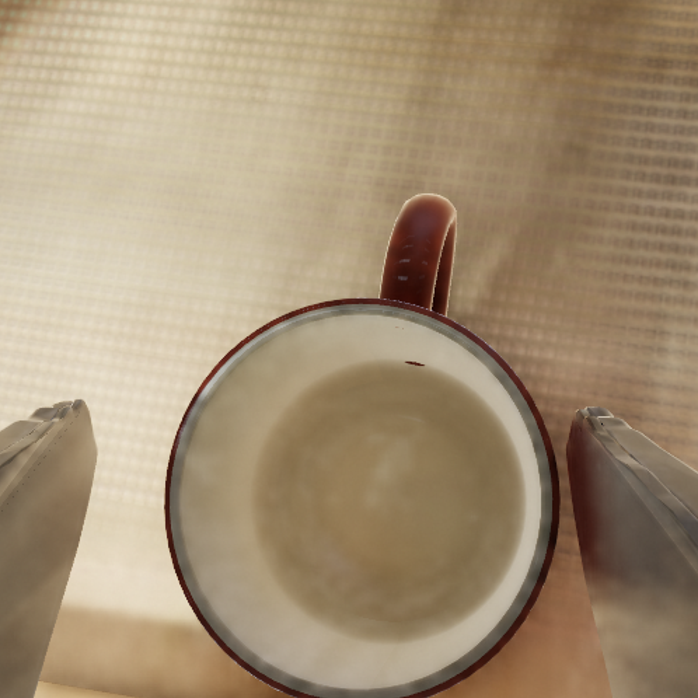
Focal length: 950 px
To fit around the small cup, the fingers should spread 6.0 cm.
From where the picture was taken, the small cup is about 18.8 cm away.
